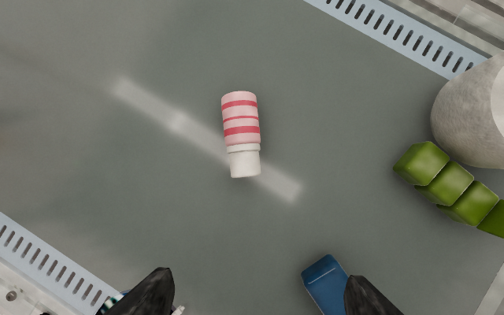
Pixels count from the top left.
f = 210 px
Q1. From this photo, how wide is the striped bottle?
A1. 3.1 cm

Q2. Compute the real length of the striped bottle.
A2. 7.2 cm

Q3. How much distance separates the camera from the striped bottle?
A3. 17.4 cm

